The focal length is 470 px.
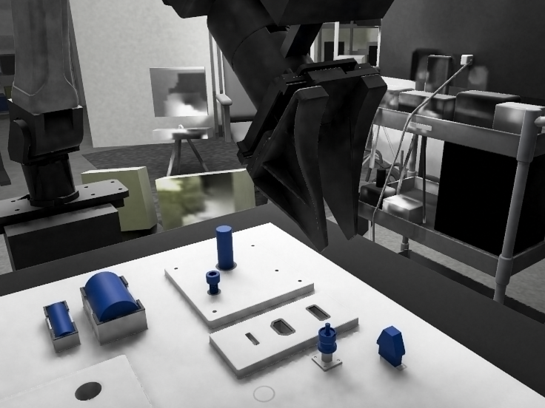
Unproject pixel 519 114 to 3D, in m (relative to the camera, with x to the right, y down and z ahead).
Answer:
(0.574, -0.209, 1.089)

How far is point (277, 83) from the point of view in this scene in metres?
0.311

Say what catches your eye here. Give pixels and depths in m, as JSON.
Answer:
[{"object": "small blue upright block", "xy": [394, 340], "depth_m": 0.347}, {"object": "small blue screw", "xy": [214, 281], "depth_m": 0.429}, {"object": "cart", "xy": [386, 111], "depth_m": 1.381}]

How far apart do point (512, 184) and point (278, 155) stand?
3.442 ft

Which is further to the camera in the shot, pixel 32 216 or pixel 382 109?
pixel 382 109

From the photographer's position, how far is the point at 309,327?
15.25 inches

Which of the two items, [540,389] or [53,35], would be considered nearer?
[540,389]

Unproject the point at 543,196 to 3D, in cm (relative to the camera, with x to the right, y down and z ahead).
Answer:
(74.1, -1.9, 128.4)

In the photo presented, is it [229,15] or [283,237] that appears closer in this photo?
[229,15]

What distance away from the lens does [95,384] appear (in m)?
0.327

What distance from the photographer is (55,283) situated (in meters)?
0.475

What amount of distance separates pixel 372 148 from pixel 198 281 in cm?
121.9

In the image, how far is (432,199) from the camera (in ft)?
5.569

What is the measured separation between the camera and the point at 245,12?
0.358m

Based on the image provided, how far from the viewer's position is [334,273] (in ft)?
1.583

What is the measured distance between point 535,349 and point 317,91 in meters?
0.275

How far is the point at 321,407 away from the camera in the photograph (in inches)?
12.54

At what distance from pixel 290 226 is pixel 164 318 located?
0.235 meters
